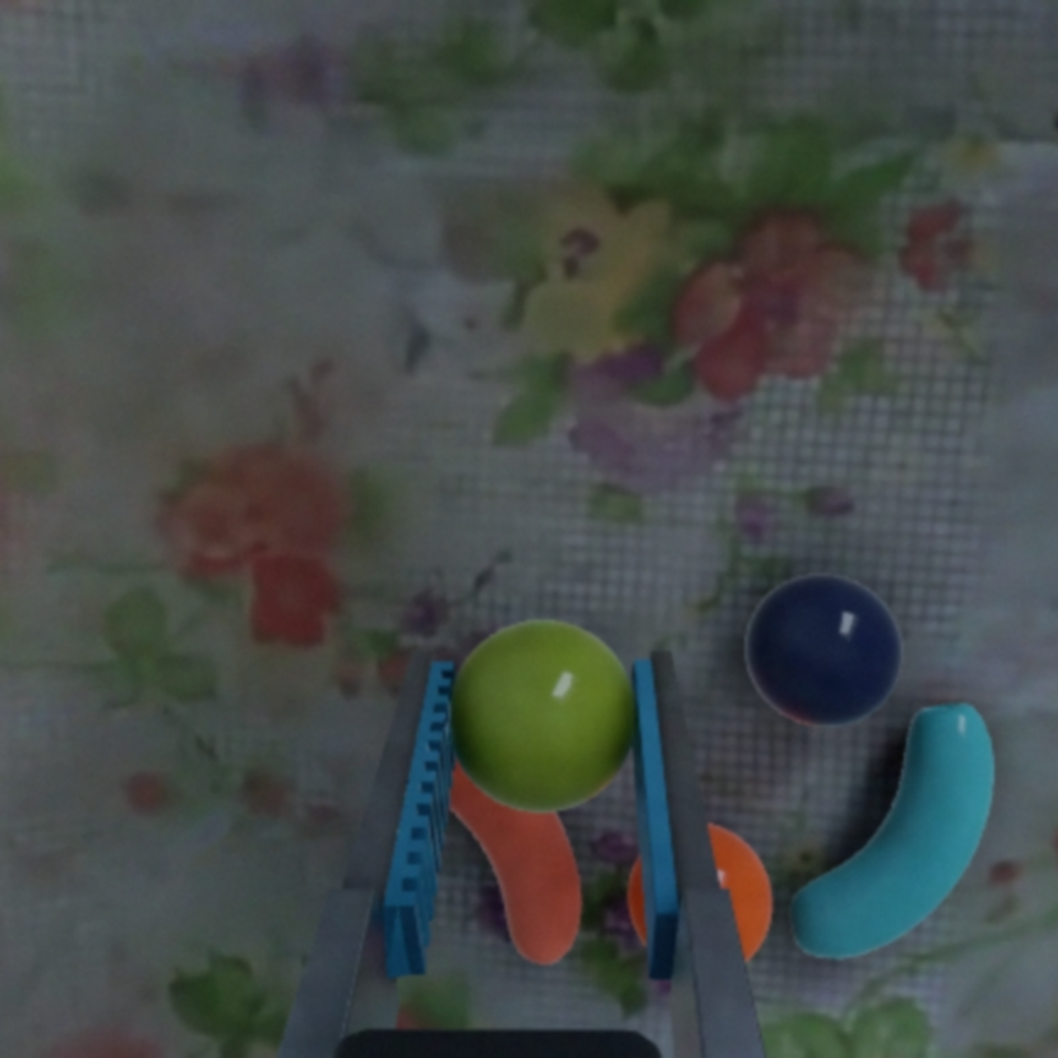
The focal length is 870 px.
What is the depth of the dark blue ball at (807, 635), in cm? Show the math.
True size: about 3.1 cm
Edge pixels: (767, 595), (878, 706)
Size in pixels = sqrt((878 - 767)^2 + (706 - 595)^2) = 157 px
Distance = focal length * true size / size in pixels = 870 * 3.1 / 157 = 17.2 cm
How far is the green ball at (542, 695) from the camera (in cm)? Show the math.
True size: about 3.1 cm
Edge pixels: (542, 620), (542, 812)
Size in pixels = 812 - 620 = 192 px
Distance = focal length * true size / size in pixels = 870 * 3.1 / 192 = 14.0 cm
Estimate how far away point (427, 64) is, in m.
0.191
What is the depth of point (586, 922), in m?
0.223
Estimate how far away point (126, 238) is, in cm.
20.1
